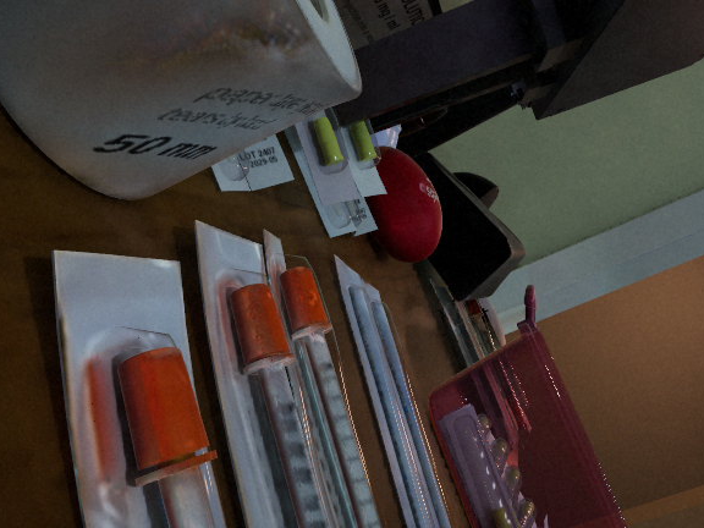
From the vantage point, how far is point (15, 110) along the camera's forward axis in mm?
107

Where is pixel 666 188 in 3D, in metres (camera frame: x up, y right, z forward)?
(0.130, 0.546, 0.972)

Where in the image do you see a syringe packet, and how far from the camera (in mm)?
(275, 482), 129 mm

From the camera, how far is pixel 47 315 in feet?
0.322

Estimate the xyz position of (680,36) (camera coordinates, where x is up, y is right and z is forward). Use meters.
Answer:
(0.087, 0.125, 0.213)

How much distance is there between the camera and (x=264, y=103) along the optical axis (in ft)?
0.364

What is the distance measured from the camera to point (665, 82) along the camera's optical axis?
972 mm

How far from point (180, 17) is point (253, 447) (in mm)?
90

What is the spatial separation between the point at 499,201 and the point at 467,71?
87.4 centimetres

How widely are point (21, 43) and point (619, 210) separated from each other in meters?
1.037

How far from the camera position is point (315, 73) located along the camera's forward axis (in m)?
0.107

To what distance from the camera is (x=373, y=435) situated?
215mm

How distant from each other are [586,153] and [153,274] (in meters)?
1.022

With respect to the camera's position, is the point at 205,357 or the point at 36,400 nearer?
the point at 36,400

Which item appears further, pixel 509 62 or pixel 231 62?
pixel 509 62

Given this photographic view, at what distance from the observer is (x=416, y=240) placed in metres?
0.332

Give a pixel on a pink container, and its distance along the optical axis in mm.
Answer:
(515, 417), 276 mm

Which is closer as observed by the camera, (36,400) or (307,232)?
(36,400)

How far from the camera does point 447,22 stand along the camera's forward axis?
0.209 m
